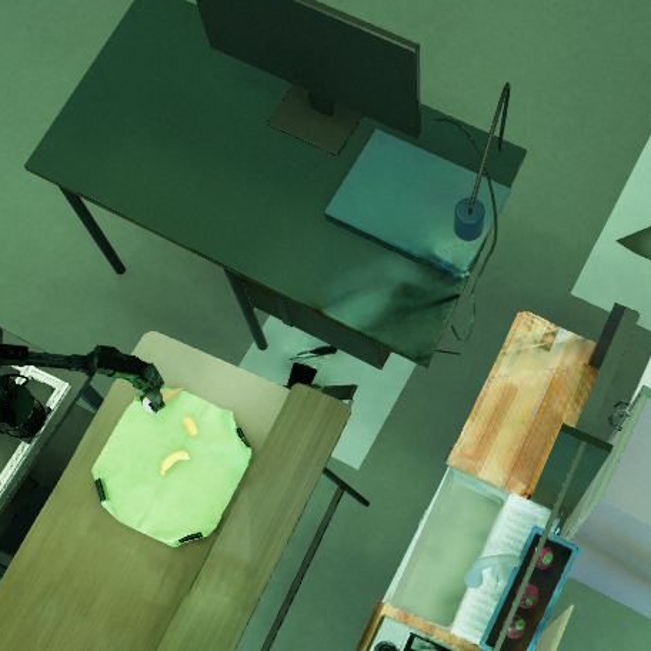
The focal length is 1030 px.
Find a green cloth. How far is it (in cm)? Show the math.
Position in the image: (183, 501)
Endpoints: (137, 530), (204, 399)
Span in the image = sqrt((204 - 137)^2 + (530 - 399)^2) = 147 px
Physical span ≈ 29.5 cm
Depth = focal length * physical span / span in the image = 1030 * 29.5 / 147 = 206.7 cm
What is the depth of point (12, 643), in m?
1.980
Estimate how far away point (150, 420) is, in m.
2.142
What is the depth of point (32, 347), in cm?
225.3
